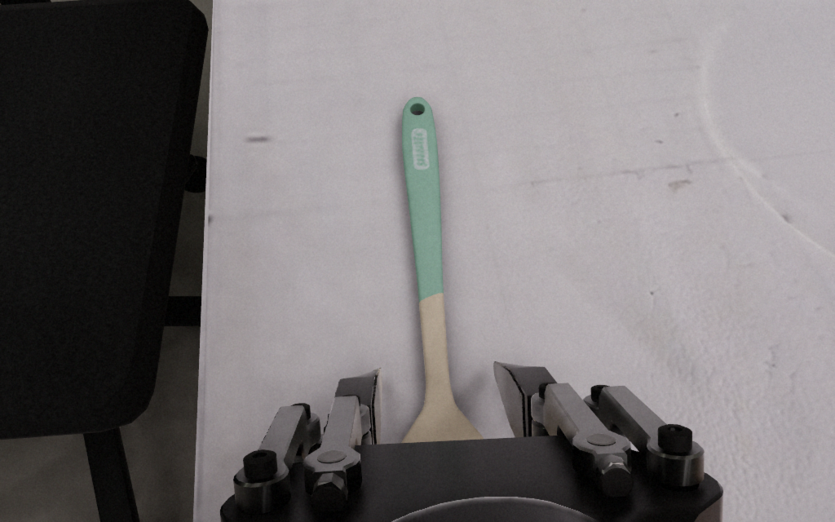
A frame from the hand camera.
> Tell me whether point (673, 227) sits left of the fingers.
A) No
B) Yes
A
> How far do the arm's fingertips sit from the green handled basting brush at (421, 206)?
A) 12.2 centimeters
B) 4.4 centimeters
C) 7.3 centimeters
C
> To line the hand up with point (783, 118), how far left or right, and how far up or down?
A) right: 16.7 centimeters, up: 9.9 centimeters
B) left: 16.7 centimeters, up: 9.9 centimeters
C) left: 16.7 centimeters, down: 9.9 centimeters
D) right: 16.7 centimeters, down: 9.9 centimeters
A
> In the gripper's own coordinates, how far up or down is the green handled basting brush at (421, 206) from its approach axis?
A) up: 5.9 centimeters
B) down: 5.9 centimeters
A
